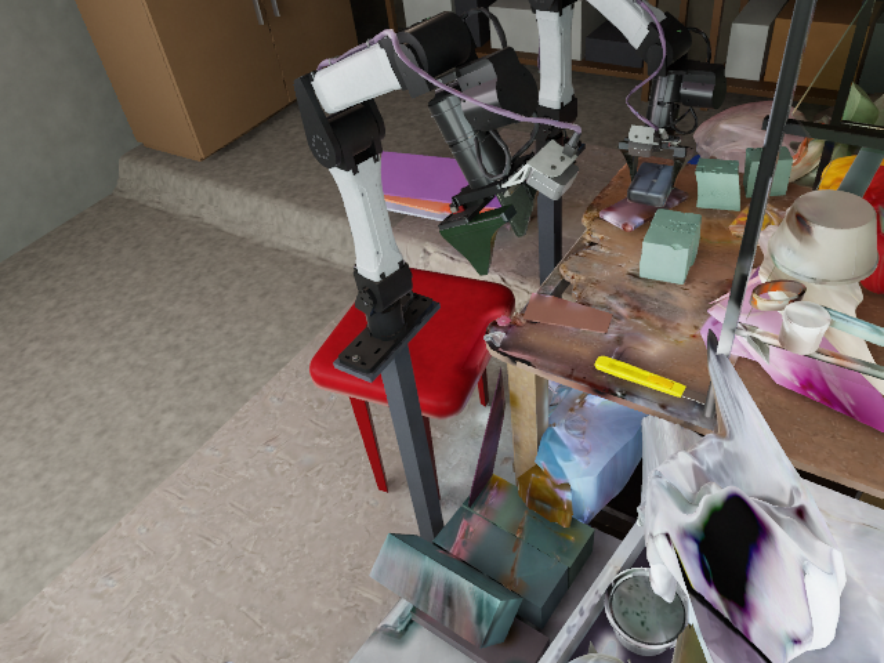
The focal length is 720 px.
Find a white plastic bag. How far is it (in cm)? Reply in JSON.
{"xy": [745, 507], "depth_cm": 79.7}
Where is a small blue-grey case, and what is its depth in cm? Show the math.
Pixel: (656, 176)
Endpoints: (632, 180), (671, 187)
Span in pixels = √((671 - 632)² + (187 - 180)²) = 40 px
Physical span ≈ 7.5 cm
Depth = focal length × physical span / span in pixels = 720 × 7.5 / 40 = 135.0 cm
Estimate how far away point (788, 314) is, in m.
0.858
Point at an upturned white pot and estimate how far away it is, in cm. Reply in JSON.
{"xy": [823, 250], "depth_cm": 93.7}
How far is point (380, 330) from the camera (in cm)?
121.0
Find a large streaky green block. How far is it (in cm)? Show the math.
Pixel: (488, 611)
Endpoints: (379, 550), (509, 628)
Span in pixels = √((509 - 379)² + (628 - 550)²) = 152 px
Physical span ≈ 24.9 cm
Depth = focal length × physical span / span in pixels = 720 × 24.9 / 152 = 117.9 cm
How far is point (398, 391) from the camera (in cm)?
131.9
